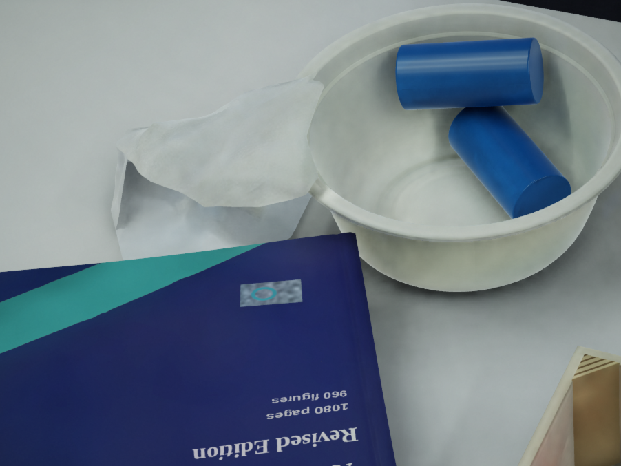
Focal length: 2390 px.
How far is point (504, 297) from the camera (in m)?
1.027
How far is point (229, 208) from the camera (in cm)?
107.2
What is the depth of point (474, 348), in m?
1.007
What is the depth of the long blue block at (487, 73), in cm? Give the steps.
Physical size ≈ 6.5 cm
Edge pixels: (396, 78), (543, 70)
Size in the image = √((543 - 396)² + (78 - 70)²) = 147 px
Depth = focal length · physical size / size in the image = 2390 · 6.5 / 147 = 105.7 cm
